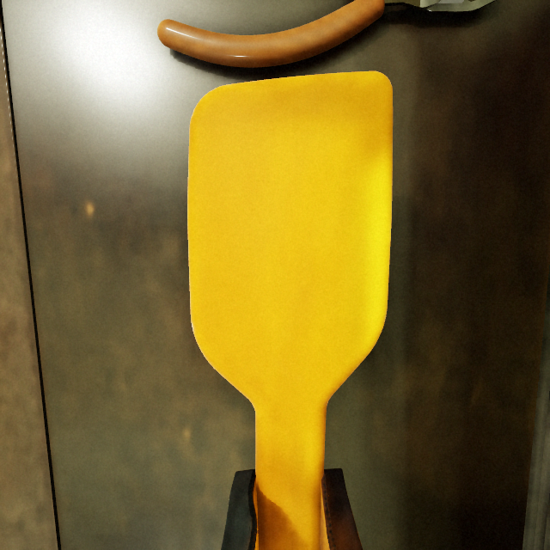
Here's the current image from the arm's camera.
Give me the range from the camera to the spatula at column 270, row 184. Report lengths in millimeters. Reply in plain English.
Roughly 91 mm from the viewpoint.
Between pixel column 196, row 183 and the spatula at column 270, row 184, what's the distance, in millimeters? Reply in plain English.
It's about 20 mm.
How far is pixel column 481, row 40 away from pixel column 106, row 273, in millimeters? Reply in plain English.
Roughly 178 mm in a straight line.
Please verify whether the lens is less than 90 mm from pixel column 176, row 169. Write 1 for yes and 0 for no.
0
